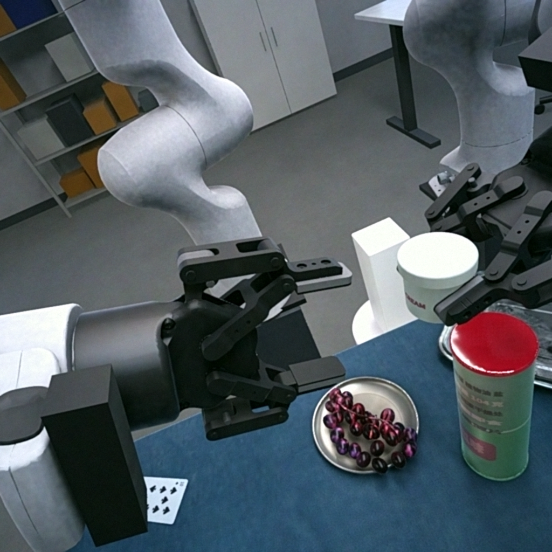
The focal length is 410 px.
* **estimated depth of the dark red grapes @ [394, 434]:** 48.5 centimeters
* **farther from lens, the spot at pixel [59, 531] or the spot at pixel [345, 447]:** the spot at pixel [345, 447]
* **3D distance between the dark red grapes @ [394, 434] and the spot at pixel [476, 335]:** 18.2 centimeters
* **the spot at pixel [230, 497] compared to the spot at pixel [476, 335], nearer:** the spot at pixel [476, 335]
* **closer: the spot at pixel [318, 490] or the spot at pixel [496, 351]:** the spot at pixel [496, 351]
* **the spot at pixel [480, 384] camera range:** 35.4 centimeters
